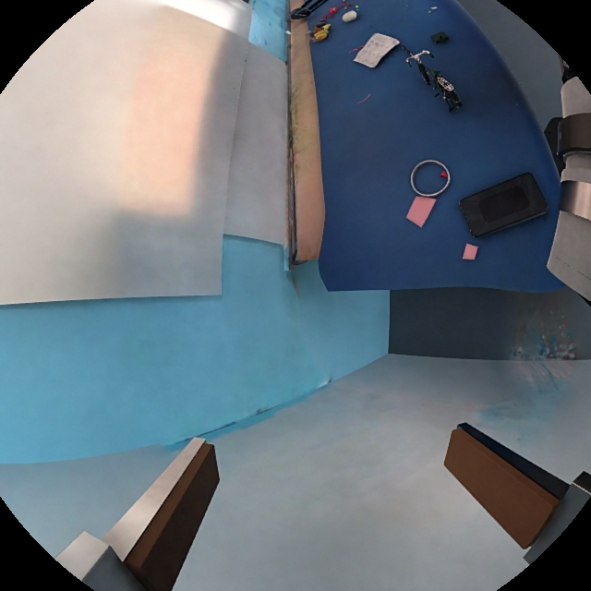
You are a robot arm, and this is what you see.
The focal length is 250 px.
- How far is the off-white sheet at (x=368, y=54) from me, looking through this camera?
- around 44.4cm
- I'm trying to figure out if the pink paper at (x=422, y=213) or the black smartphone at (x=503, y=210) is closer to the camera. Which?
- the black smartphone
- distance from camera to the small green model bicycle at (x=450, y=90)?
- around 28.3cm
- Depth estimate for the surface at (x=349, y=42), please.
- around 48.3cm
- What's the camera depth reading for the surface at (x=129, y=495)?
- around 24.4cm
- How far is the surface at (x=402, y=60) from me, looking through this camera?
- around 39.1cm
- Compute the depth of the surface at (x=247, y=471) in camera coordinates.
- around 37.1cm
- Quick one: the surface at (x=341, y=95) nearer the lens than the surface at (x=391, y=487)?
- no
